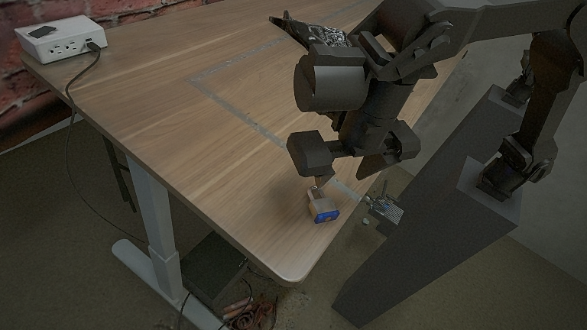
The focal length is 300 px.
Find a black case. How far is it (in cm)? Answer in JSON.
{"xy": [206, 270], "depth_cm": 115.2}
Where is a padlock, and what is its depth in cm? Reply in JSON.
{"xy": [328, 211], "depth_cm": 50.9}
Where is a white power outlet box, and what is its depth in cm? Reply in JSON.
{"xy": [76, 32], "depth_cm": 63.0}
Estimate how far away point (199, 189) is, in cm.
50.5
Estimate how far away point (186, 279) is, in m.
1.14
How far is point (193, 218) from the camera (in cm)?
141.1
